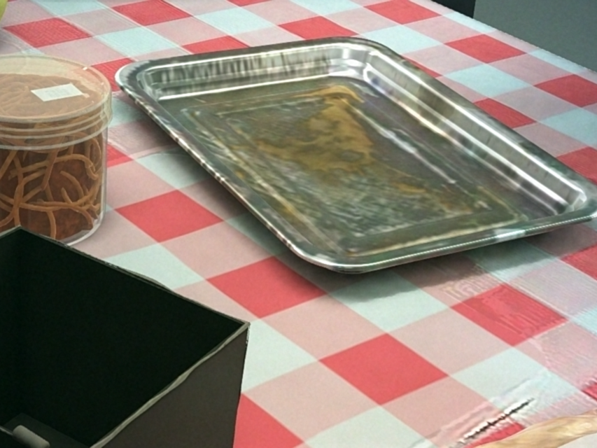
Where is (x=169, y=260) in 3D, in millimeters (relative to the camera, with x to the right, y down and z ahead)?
(-61, 18, 686)

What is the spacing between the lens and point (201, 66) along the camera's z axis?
2.826ft

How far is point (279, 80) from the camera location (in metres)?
0.885

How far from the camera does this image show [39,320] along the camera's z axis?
0.544 metres

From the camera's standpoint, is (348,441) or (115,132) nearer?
(348,441)

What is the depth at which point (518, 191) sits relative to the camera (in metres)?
0.780

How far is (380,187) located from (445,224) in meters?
0.050

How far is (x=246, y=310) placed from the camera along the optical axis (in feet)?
2.139

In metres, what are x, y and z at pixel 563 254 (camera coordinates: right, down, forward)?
(0.134, 0.015, 0.724)

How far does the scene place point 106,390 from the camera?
0.535m

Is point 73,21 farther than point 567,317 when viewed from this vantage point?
Yes

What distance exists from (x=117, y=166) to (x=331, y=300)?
0.166 meters

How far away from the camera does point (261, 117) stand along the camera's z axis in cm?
83.8

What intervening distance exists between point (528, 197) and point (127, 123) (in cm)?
23.0

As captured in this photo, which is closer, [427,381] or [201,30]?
[427,381]

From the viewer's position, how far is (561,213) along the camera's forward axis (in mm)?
755

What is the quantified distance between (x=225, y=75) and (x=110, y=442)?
47.2 centimetres
